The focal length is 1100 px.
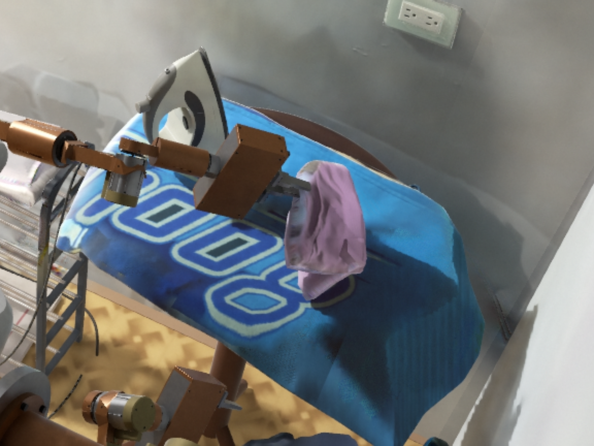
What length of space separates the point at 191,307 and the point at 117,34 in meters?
0.73

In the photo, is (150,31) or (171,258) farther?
(150,31)

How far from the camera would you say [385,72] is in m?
2.08

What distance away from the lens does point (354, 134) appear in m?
2.21

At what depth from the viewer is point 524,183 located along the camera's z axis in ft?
6.95

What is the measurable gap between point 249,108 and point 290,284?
42.3cm

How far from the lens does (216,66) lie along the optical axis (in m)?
2.23

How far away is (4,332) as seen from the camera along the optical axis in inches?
47.63

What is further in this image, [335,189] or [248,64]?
[248,64]

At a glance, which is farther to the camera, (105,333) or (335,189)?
(105,333)

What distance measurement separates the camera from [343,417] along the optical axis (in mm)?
1829

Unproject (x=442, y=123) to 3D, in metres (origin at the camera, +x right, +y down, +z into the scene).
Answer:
(0.277, -0.189, 2.104)

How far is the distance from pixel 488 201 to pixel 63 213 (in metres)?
0.82

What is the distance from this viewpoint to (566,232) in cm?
215.5

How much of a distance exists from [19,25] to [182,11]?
41.9 centimetres

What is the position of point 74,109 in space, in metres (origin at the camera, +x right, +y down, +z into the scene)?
(-0.499, -0.253, 2.472)

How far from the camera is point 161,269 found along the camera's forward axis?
182.6cm
